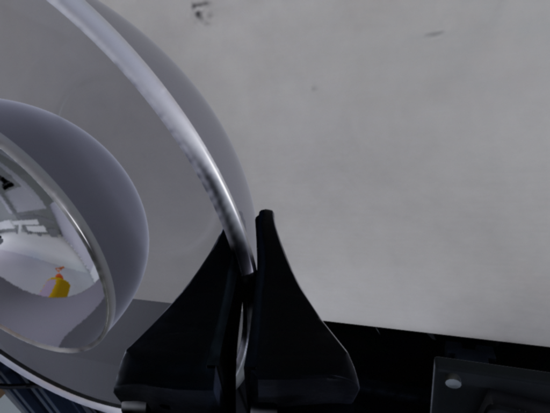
(1) distance from camera to the point at (340, 113)? Report lengths in millimeters.
Solution: 178
(2) For this image, determine the depth of the point at (413, 98). Report lengths in millimeters.
Solution: 164
(3) Please report the distance between the lens and the point at (548, 334). Report lengths in millimeters.
Solution: 207
(4) What distance is there between the point at (415, 89) and the point at (340, 113)? Report lengths in millimeters.
Solution: 38
